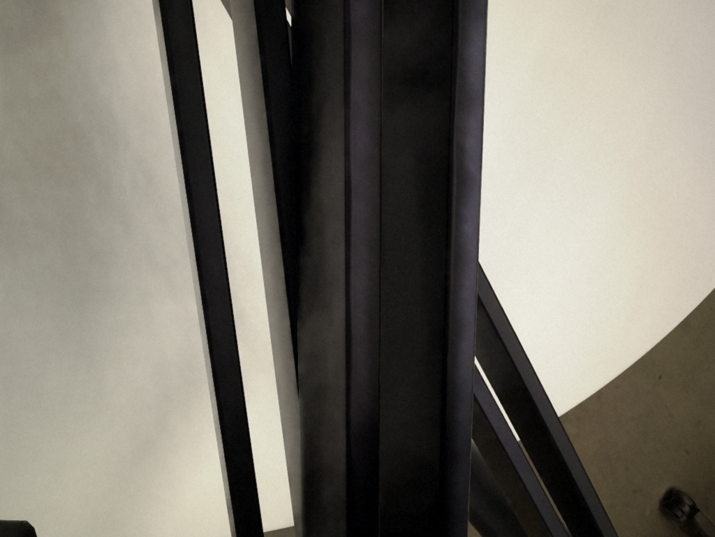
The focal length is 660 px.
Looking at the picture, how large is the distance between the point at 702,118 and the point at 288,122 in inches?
14.67

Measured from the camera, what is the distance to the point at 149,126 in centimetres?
29.5

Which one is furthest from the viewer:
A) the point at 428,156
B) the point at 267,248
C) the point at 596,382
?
the point at 596,382

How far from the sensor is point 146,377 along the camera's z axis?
0.316 m

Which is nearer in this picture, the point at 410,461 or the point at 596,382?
the point at 410,461

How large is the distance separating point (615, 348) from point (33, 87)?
1.131 ft

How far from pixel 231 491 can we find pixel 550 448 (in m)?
0.090

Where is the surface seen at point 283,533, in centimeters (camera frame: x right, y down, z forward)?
(-12.8, 46.2, 115.2)

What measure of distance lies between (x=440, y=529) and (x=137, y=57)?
0.850 ft

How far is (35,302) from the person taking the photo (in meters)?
0.294

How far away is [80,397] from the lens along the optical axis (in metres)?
0.308

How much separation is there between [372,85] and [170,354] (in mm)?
269

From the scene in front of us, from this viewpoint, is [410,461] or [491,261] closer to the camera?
[410,461]

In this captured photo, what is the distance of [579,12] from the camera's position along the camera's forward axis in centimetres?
35.2

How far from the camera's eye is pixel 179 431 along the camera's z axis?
327 mm

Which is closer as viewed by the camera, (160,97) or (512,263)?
(160,97)

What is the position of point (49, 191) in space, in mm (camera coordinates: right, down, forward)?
(-134, -34, 287)

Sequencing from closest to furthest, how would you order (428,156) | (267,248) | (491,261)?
1. (428,156)
2. (267,248)
3. (491,261)

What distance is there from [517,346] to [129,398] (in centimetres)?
22.5

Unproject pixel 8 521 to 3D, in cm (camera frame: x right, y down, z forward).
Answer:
(-2.6, 1.9, 4.9)

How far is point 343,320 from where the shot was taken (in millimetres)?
79

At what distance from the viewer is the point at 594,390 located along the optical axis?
0.407 m

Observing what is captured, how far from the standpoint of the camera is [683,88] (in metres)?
0.384
